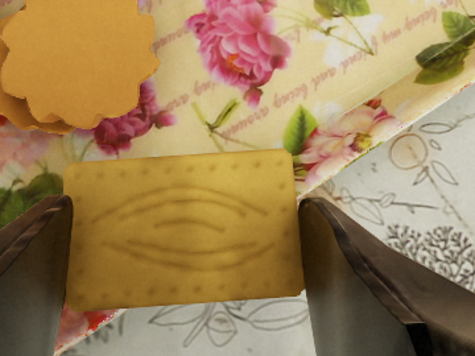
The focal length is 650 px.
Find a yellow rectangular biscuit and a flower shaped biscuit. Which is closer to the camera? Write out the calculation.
Yellow rectangular biscuit: pixel (205, 252), depth ≈ 14.5 cm
Flower shaped biscuit: pixel (93, 77), depth ≈ 18.2 cm
Depths: 14.5 < 18.2
Answer: yellow rectangular biscuit
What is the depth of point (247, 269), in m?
0.144
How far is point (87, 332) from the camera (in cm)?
18.1
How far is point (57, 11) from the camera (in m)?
0.185
